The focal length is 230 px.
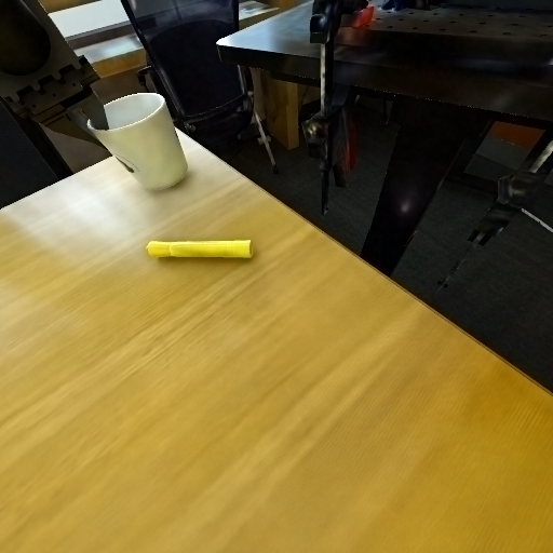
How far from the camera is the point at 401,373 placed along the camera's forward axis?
175mm

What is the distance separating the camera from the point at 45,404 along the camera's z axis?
0.630 ft

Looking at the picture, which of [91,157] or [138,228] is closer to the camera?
[138,228]

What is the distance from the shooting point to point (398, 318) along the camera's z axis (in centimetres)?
19.7

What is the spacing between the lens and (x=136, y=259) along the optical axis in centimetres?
26.7

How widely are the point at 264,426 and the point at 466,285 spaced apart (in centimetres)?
115.2

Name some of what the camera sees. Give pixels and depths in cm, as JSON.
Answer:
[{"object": "white mug", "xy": [144, 157], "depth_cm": 28.4}, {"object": "yellow marker", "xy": [214, 245], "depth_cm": 24.1}]

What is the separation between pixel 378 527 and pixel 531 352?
110.1 cm

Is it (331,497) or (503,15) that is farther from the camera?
(503,15)

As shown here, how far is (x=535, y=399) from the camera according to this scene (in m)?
0.158

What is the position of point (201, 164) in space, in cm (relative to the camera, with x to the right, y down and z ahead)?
(-11.8, -17.6, 35.7)

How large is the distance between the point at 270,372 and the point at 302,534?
0.093m

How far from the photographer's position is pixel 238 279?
0.237 m

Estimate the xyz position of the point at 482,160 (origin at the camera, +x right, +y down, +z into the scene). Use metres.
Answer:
(1.245, -0.702, 1.376)

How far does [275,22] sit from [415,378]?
0.508 m

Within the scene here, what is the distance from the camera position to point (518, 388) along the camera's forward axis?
162mm

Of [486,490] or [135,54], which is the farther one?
[135,54]

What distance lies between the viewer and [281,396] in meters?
0.175
